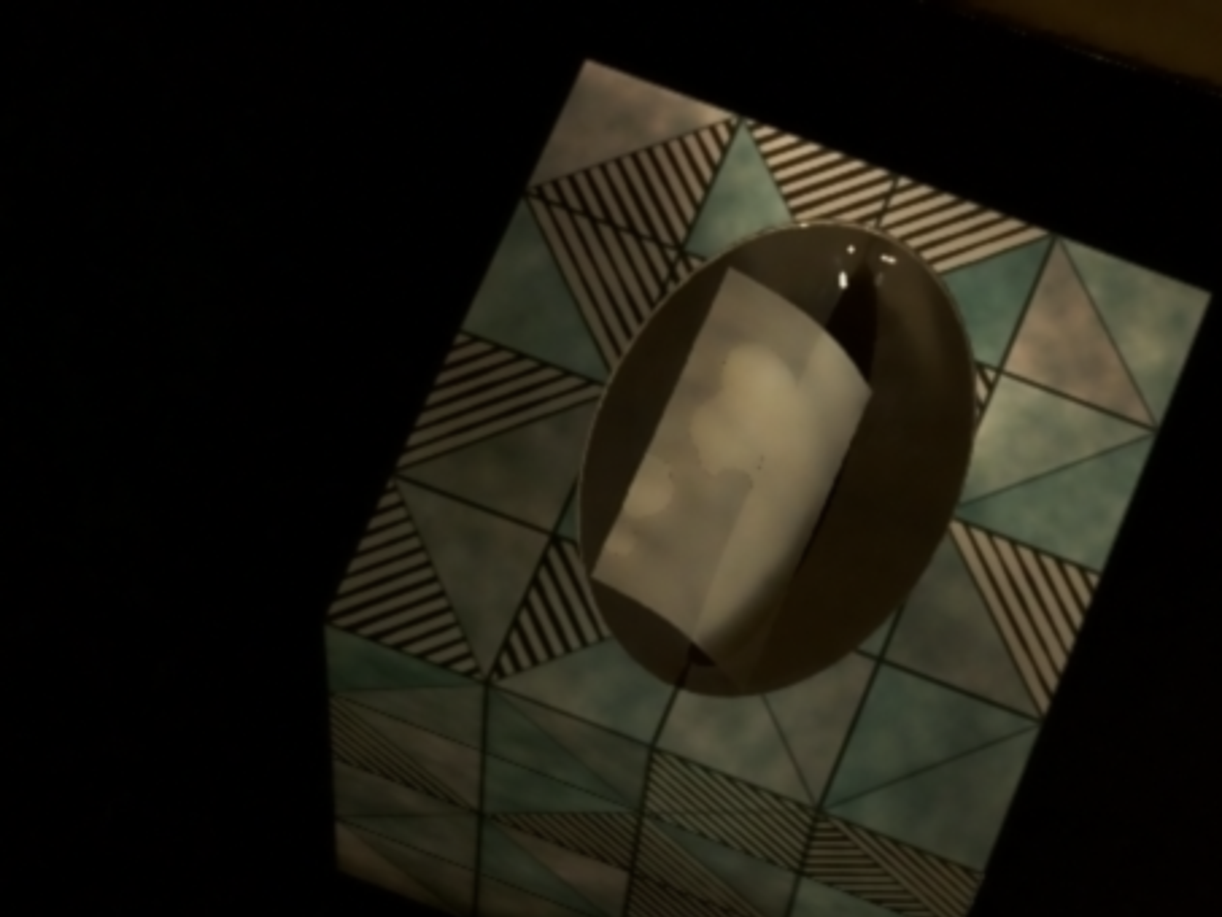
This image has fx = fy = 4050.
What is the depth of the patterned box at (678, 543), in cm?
64.3
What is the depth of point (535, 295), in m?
0.653
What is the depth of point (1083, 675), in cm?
77.9
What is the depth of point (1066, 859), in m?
0.766
